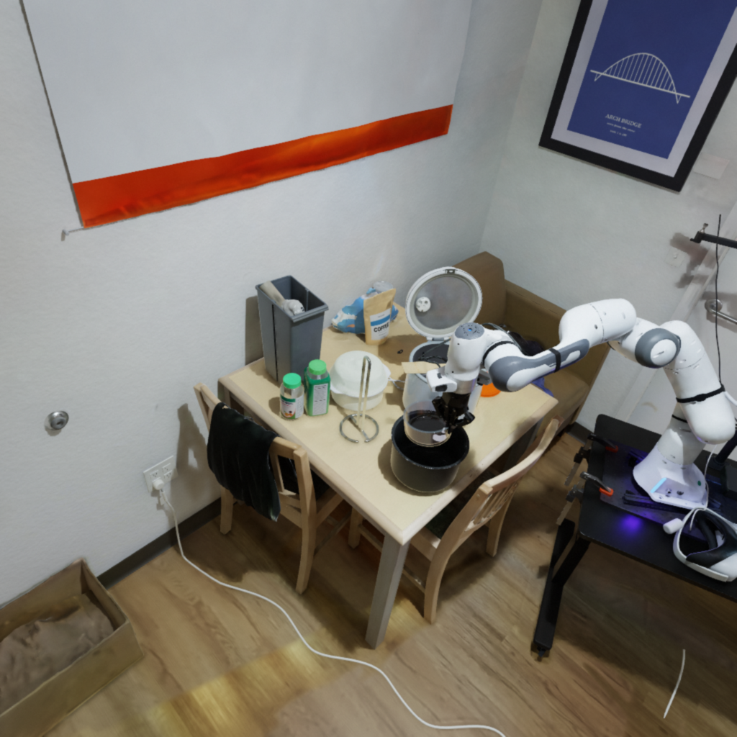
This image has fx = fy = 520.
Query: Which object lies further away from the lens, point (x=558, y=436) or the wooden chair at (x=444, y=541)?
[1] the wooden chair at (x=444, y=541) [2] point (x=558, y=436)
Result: [2] point (x=558, y=436)
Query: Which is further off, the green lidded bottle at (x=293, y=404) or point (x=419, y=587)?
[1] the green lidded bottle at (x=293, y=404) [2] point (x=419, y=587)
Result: [2] point (x=419, y=587)
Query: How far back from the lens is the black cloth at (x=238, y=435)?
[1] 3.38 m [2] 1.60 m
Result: [2] 1.60 m
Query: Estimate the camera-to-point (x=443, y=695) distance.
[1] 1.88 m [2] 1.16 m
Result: [1] 1.88 m
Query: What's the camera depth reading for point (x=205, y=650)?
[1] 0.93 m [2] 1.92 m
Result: [2] 1.92 m
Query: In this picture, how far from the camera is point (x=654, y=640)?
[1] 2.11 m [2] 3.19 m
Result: [1] 2.11 m
